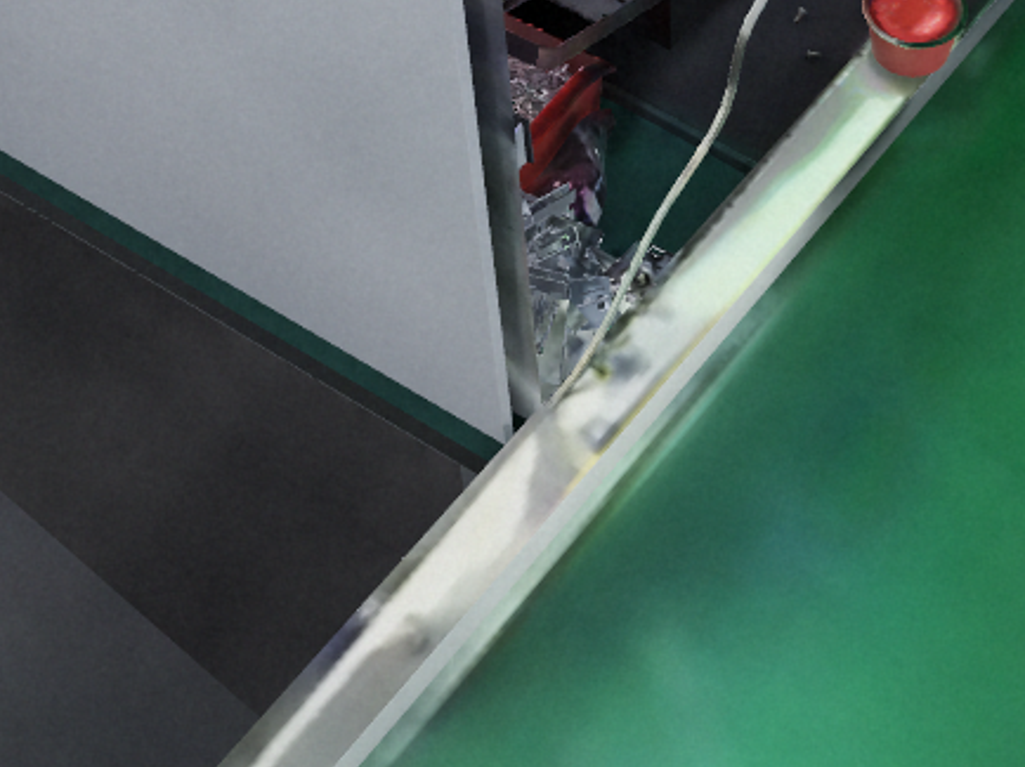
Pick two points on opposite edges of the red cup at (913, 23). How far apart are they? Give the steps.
Real size: about 6.7 cm
Endpoints: (869, 23), (965, 23)
Apparent size = 965 - 869 = 96 px
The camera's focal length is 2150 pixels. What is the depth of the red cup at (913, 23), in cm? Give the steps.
Depth = focal length * real size / apparent size = 2150 * 6.7 / 96 = 150.1 cm
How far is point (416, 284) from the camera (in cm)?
131.9
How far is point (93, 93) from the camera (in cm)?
140.9
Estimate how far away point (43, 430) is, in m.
2.309
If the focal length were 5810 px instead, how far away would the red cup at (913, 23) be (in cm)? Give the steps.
Depth = focal length * real size / apparent size = 5810 * 6.7 / 96 = 405.5 cm
